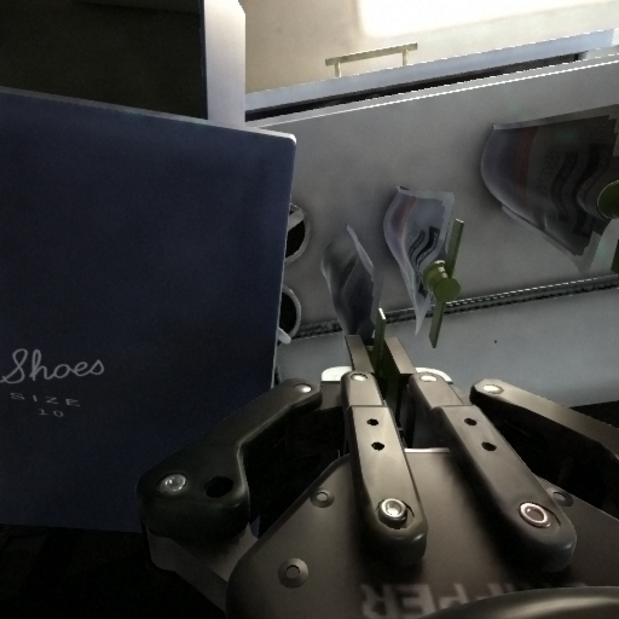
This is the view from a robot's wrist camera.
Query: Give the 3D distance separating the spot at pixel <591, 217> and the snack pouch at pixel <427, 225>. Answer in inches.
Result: The 3D distance between the spot at pixel <591, 217> and the snack pouch at pixel <427, 225> comes to 3.1 inches.
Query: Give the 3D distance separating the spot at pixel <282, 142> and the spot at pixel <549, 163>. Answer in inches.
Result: The 3D distance between the spot at pixel <282, 142> and the spot at pixel <549, 163> comes to 6.3 inches.
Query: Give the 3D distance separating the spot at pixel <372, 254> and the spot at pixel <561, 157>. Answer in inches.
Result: The 3D distance between the spot at pixel <372, 254> and the spot at pixel <561, 157> comes to 5.4 inches.
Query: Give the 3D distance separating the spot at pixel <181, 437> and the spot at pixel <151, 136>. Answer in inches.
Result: The 3D distance between the spot at pixel <181, 437> and the spot at pixel <151, 136> comes to 6.3 inches.
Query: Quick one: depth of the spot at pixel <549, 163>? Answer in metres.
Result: From the viewpoint of this photo, the spot at pixel <549, 163> is 0.210 metres away.
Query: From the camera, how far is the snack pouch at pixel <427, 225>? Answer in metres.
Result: The distance from the camera to the snack pouch at pixel <427, 225> is 0.216 metres.
